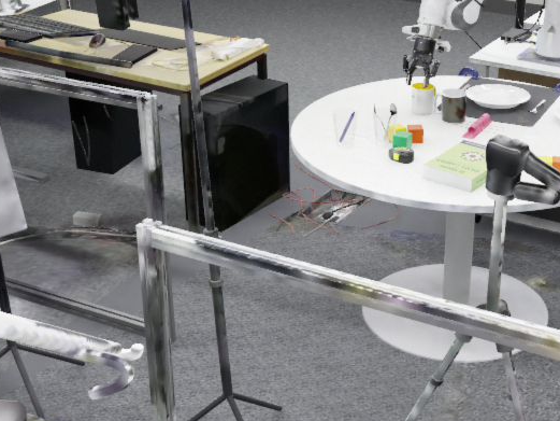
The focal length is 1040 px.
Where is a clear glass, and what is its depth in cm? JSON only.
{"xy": [388, 129], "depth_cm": 339.8}
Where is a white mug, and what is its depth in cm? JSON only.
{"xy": [418, 108], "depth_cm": 370.5}
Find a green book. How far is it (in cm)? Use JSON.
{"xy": [461, 159], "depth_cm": 325.5}
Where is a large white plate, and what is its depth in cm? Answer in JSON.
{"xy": [490, 96], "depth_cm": 387.0}
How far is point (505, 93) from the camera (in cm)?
390.7
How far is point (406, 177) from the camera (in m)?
3.240
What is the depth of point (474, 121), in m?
3.681
